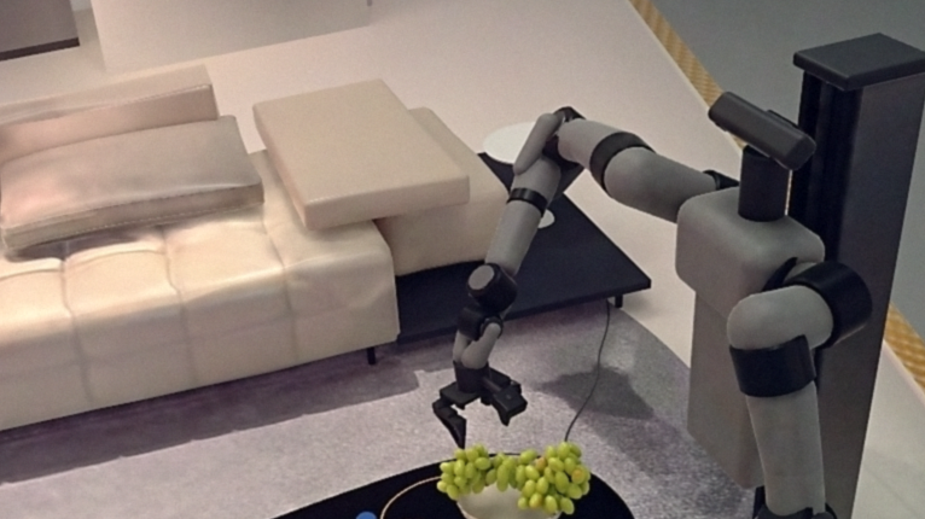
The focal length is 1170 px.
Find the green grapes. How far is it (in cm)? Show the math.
Pixel: (558, 489)
Edges: (440, 477), (590, 477)
Size in pixels = 590 - 440 = 150 px
True size ≈ 25.6 cm
Distance from the camera = focal length × true size / size in pixels = 1170 × 25.6 / 150 = 199.7 cm
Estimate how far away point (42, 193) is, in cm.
318.8
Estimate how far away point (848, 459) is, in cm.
175.7
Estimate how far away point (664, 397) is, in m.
2.90
